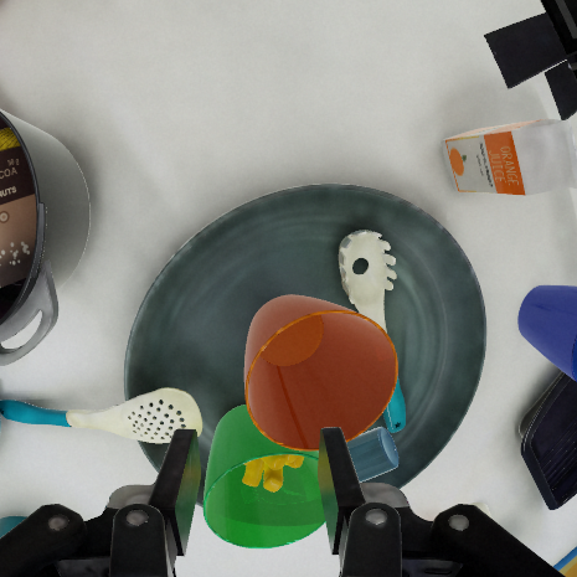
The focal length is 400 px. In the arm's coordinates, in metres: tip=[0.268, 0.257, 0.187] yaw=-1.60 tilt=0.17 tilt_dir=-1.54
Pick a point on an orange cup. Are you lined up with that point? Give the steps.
Orange cup: pixel (310, 351)
Going straight down, the gripper lands at: (223, 320)
Gap right in the picture: about 0.057 m
Gap up in the picture: about -0.024 m
Picture right, in the arm's axes = (cos(yaw), sin(yaw)) = (cos(-1.60), sin(-1.60)) = (-0.029, -1.000)
Picture up, in the arm's axes = (-sin(yaw), cos(yaw)) = (1.000, -0.029)
Move = gap right * picture right + gap up * picture up = 0.057 * (-0.029, -1.000) + (-0.024) * (1.000, -0.029) = (-0.026, -0.056) m
Target = tip + move = (0.268, 0.257) + (-0.026, -0.056) = (0.242, 0.201) m
Length of the move = sqrt((-0.026)^2 + (-0.056)^2) = 0.062 m
Lined up (within 0.02 m)? 0.062 >= 0.02, so no
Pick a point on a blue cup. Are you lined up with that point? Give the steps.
Blue cup: pixel (559, 335)
Going straight down, the gripper lands at: (223, 320)
Gap right in the picture: about 0.245 m
Gap up in the picture: about -0.018 m
Picture right, in the arm's axes = (cos(yaw), sin(yaw)) = (cos(-1.60), sin(-1.60)) = (-0.029, -1.000)
Picture up, in the arm's axes = (-sin(yaw), cos(yaw)) = (1.000, -0.029)
Move = gap right * picture right + gap up * picture up = 0.245 * (-0.029, -1.000) + (-0.018) * (1.000, -0.029) = (-0.025, -0.244) m
Target = tip + move = (0.268, 0.257) + (-0.025, -0.244) = (0.243, 0.013) m
Length of the move = sqrt((-0.025)^2 + (-0.244)^2) = 0.245 m
Lined up (within 0.02 m)? 0.245 >= 0.02, so no
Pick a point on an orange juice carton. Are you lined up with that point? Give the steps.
Orange juice carton: pixel (496, 166)
Going straight down, the gripper lands at: (223, 320)
Gap right in the picture: about 0.163 m
Gap up in the picture: about 0.102 m
Picture right, in the arm's axes = (cos(yaw), sin(yaw)) = (cos(-1.60), sin(-1.60)) = (-0.029, -1.000)
Picture up, in the arm's axes = (-sin(yaw), cos(yaw)) = (1.000, -0.029)
Move = gap right * picture right + gap up * picture up = 0.163 * (-0.029, -1.000) + 0.102 * (1.000, -0.029) = (0.097, -0.166) m
Target = tip + move = (0.268, 0.257) + (0.097, -0.166) = (0.365, 0.091) m
Length of the move = sqrt(0.097^2 + (-0.166)^2) = 0.192 m
Lined up (within 0.02 m)? 0.192 >= 0.02, so no
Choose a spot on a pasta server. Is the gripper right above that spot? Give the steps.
Pasta server: pixel (362, 294)
Going straight down, the gripper lands at: (223, 320)
Gap right in the picture: about 0.093 m
Gap up in the picture: about 0.014 m
Picture right, in the arm's axes = (cos(yaw), sin(yaw)) = (cos(-1.60), sin(-1.60)) = (-0.029, -1.000)
Picture up, in the arm's axes = (-sin(yaw), cos(yaw)) = (1.000, -0.029)
Move = gap right * picture right + gap up * picture up = 0.093 * (-0.029, -1.000) + 0.014 * (1.000, -0.029) = (0.011, -0.093) m
Target = tip + move = (0.268, 0.257) + (0.011, -0.093) = (0.279, 0.164) m
Length of the move = sqrt(0.011^2 + (-0.093)^2) = 0.094 m
Lined up (within 0.02 m)? 0.094 >= 0.02, so no
